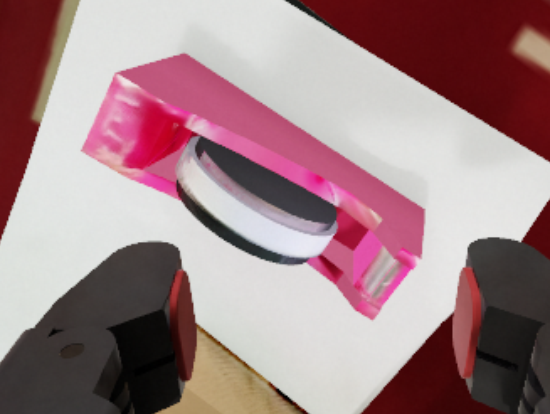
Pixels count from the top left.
- From the camera, how far is the pink tape dispenser at (x=143, y=123)?
- 24.0 centimeters
- For point (x=84, y=332) and point (x=36, y=403), whose distance to the camera is larger?
- Point (x=84, y=332)
- Can you tell if point (x=312, y=184) is more than 10 centimeters away from the camera?
- Yes
- depth of point (x=214, y=128)
- 24.8 centimeters
- Compute the depth of point (x=229, y=194) in camera coordinates.
- 22.0 centimeters
- Between the pink tape dispenser at (x=143, y=123) and point (x=229, y=194), what's the distance?
- 5.6 centimeters
- Tell me how far into the scene point (x=138, y=344) sits, measured from the camera.
- 15.0 centimeters
